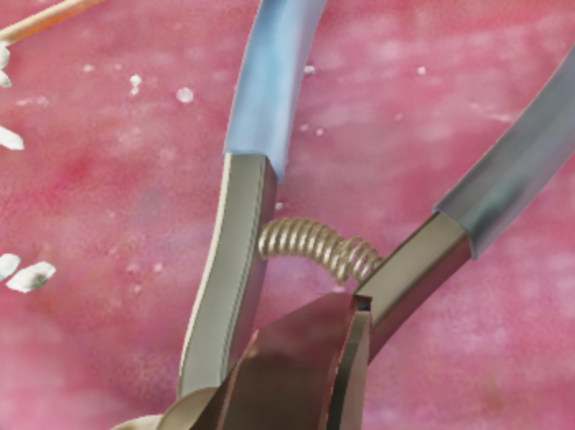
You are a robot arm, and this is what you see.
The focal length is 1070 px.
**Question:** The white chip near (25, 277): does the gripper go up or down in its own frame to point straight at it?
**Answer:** To aim directly at the white chip near (25, 277), the end effector must shift, in its own frame, down.

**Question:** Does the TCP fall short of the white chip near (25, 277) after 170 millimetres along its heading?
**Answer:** no

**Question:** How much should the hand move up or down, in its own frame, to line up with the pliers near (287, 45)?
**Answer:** The up/down move of the end effector in its own frame that lines it up with the pliers near (287, 45) is 20 millimetres down.

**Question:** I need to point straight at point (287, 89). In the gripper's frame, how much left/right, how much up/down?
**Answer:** Aligning the claw with point (287, 89) in the gripper's own frame takes 45 millimetres left and 27 millimetres down.

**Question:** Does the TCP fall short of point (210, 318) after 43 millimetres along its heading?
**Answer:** yes

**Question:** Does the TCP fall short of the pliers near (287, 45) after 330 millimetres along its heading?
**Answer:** no

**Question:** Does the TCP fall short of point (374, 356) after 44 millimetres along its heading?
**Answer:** yes

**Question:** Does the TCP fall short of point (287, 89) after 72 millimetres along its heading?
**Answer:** yes

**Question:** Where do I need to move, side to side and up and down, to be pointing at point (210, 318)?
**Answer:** 55 millimetres left and 56 millimetres down in the gripper's frame.

